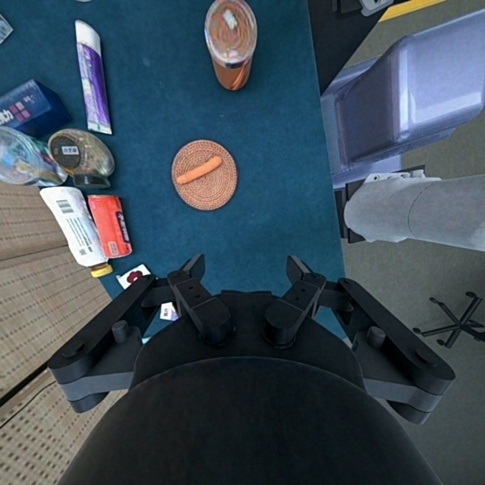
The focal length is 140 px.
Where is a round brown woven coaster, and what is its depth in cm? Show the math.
Pixel: (212, 184)
Edge pixels: (173, 159), (234, 190)
Size in the image = √((234 - 173)² + (190 - 159)²) = 68 px
Physical size ≈ 16.3 cm
Distance = focal length × physical size / size in the image = 140 × 16.3 / 68 = 33.6 cm
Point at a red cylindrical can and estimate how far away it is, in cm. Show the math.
Pixel: (110, 219)
Edge pixels: (102, 195), (118, 257)
Size in the image = √((118 - 102)² + (257 - 195)²) = 64 px
Physical size ≈ 14.7 cm
Distance = focal length × physical size / size in the image = 140 × 14.7 / 64 = 32.2 cm
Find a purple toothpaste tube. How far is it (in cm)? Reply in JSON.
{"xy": [90, 69], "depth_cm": 27.9}
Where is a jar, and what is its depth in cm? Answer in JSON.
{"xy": [77, 155], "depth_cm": 28.0}
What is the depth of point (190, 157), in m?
0.343
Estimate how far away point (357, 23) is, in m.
0.329
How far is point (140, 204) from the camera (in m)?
0.371
